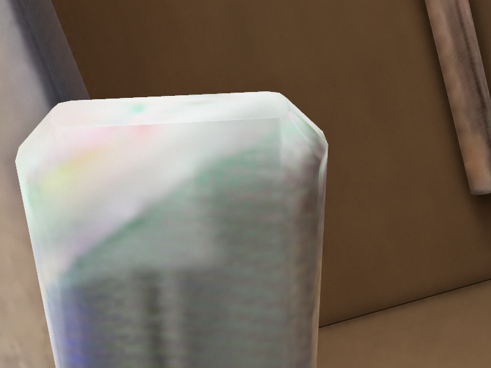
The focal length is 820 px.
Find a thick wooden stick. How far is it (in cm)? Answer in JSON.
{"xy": [458, 68], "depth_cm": 22.2}
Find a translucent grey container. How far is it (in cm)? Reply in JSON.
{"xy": [114, 198], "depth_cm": 5.5}
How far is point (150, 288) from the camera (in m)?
0.060
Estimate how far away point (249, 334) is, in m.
0.063
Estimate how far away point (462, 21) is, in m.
0.218
